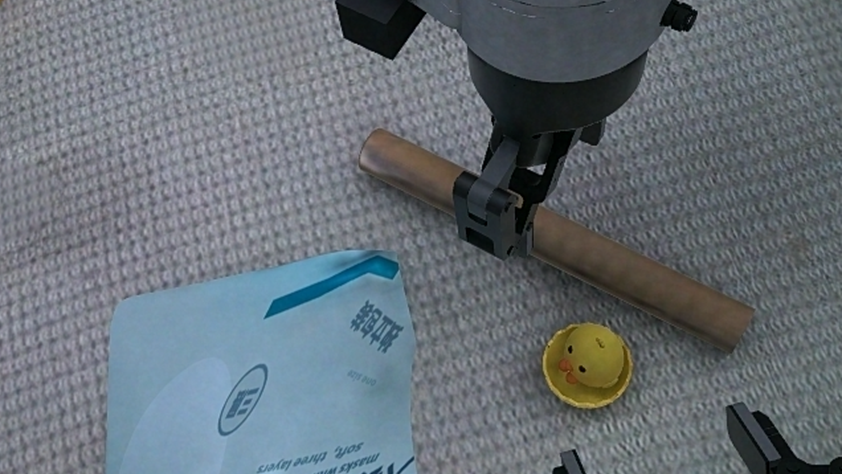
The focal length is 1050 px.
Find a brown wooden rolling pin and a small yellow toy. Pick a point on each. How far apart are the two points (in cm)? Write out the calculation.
Brown wooden rolling pin: pixel (679, 289), depth ≈ 56.9 cm
Small yellow toy: pixel (599, 355), depth ≈ 55.2 cm
Difference across the image ≈ 5.9 cm
Depth difference = 56.9 - 55.2 = 1.7 cm
Total distance = √(difference across the image² + depth difference²) = √(5.9² + 1.7²) = 6.1 cm
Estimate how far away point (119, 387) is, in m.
0.623
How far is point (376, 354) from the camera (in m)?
0.607
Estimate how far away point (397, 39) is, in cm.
43.6
